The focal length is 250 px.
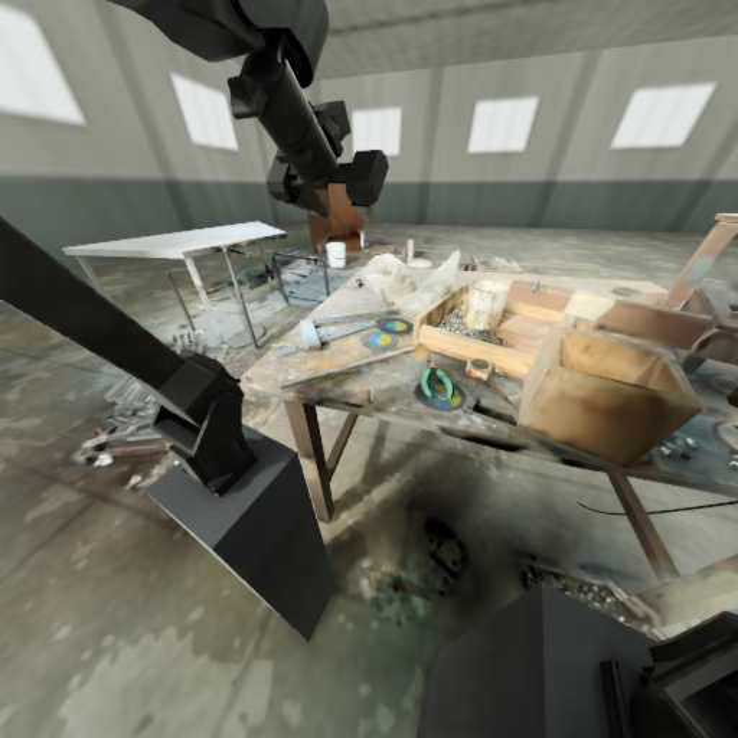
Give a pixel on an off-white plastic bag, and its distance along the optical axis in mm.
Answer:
(391, 271), 735 mm

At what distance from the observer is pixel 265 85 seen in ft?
0.771

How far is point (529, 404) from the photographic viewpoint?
14.40 inches

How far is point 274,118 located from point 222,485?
1.382 feet

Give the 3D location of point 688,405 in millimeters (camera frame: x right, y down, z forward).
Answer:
(344, 40, 264)

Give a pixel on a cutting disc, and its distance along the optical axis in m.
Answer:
(461,398), 0.455 m

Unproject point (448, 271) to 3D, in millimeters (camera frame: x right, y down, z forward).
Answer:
(243, -296, 745)

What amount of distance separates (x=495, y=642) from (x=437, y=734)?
1.024ft

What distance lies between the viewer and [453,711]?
0.384m

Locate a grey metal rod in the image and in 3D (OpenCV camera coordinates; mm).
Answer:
(378, 359), at (21, -21, 546)

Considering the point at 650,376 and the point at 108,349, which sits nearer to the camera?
the point at 108,349

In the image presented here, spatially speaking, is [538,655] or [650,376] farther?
[650,376]

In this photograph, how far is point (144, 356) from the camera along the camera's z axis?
0.684ft

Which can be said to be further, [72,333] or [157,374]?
[157,374]

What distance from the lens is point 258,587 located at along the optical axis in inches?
14.92

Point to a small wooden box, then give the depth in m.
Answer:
(588, 391), 0.310 m

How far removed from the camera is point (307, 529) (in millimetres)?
480

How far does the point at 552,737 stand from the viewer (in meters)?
0.177

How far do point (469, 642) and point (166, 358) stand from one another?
0.616m

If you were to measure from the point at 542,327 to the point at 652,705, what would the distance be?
0.668 meters

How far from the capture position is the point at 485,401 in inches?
17.21
